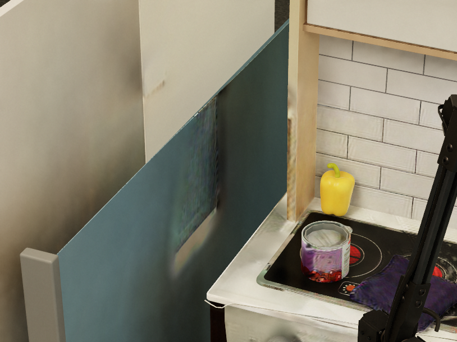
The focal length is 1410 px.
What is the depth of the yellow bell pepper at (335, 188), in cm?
198.7
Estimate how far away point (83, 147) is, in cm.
195.7
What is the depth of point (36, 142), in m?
1.826
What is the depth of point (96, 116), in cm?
197.4
